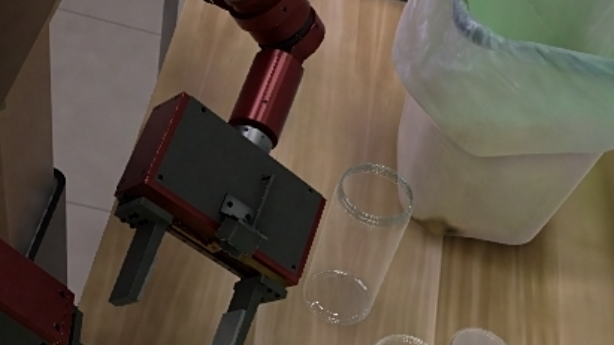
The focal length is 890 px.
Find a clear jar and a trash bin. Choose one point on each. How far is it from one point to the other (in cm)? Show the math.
Clear jar: at (365, 202), depth ≈ 84.3 cm
Trash bin: at (492, 76), depth ≈ 78.3 cm
Difference across the image ≈ 15.5 cm
Depth difference = 84.3 - 78.3 = 6.0 cm
Distance = sqrt(difference across the image^2 + depth difference^2) = sqrt(15.5^2 + 6.0^2) = 16.6 cm
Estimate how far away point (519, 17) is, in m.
0.981
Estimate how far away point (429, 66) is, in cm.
80.2
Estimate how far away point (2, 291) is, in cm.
50.5
